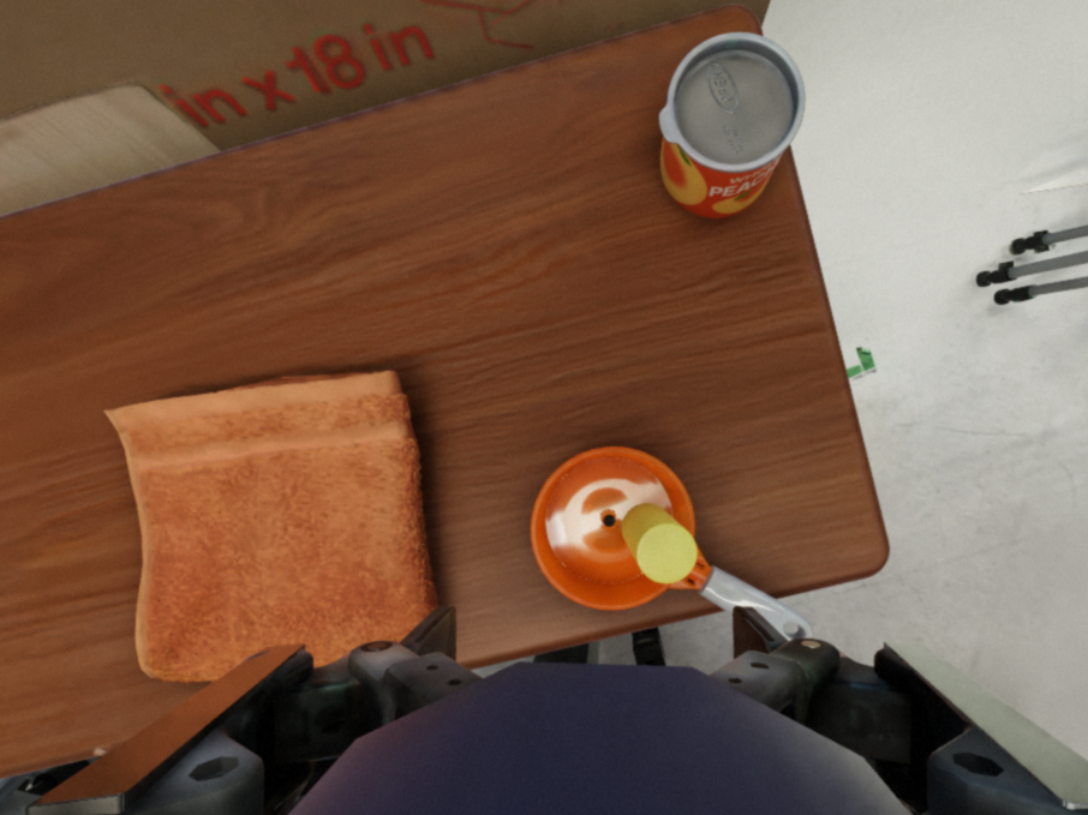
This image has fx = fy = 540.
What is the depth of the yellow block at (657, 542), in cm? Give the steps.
True size ≈ 2.9 cm
Edges: (633, 556), (684, 528)
Apparent size = √((684 − 633)² + (556 − 528)²) = 58 px
Depth = focal length × true size / apparent size = 540 × 2.9 / 58 = 27.0 cm
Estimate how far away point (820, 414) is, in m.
0.32
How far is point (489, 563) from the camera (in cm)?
32.7
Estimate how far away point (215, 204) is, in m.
0.33
